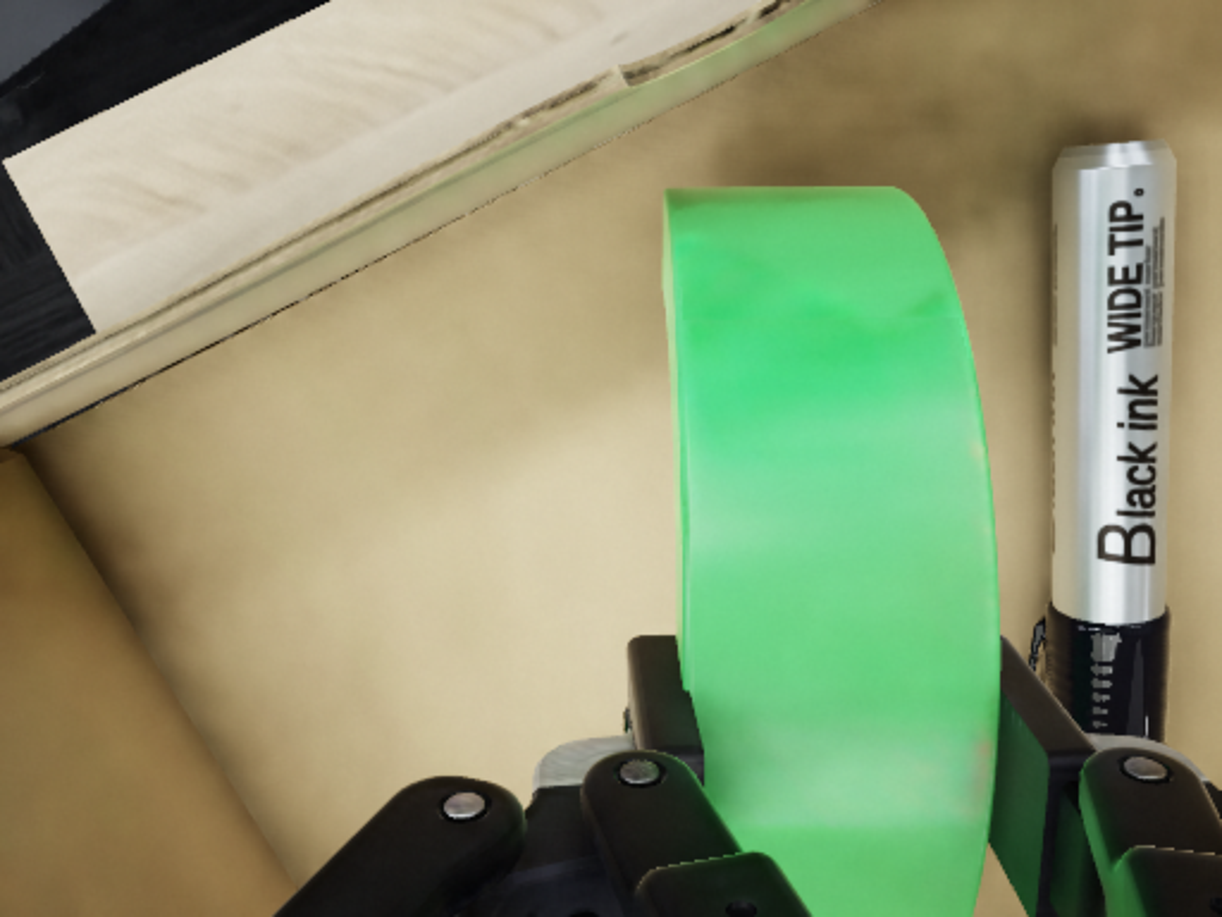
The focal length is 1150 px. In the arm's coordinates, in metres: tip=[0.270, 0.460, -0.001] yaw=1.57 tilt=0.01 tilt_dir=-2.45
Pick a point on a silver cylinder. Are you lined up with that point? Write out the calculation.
Silver cylinder: pixel (1113, 548)
Going straight down, the gripper lands at: (752, 539)
Error right in the picture ≈ 0.065 m
Error up in the picture ≈ 0.005 m
Picture right, in the arm's axes = (cos(yaw), sin(yaw)) = (cos(1.57), sin(1.57)) = (0.001, 1.000)
Picture up, in the arm's axes = (-sin(yaw), cos(yaw)) = (-1.000, 0.001)
Move = error right * picture right + error up * picture up = 0.065 * (0.001, 1.000) + 0.005 * (-1.000, 0.001) = (-0.005, 0.065) m
New position = tip + move = (0.270, 0.460) + (-0.005, 0.065) = (0.265, 0.525) m
Distance to move = sqrt((-0.005)^2 + 0.065^2) = 0.065 m
Lined up (within 0.02 m)? 0.065 >= 0.02, so no
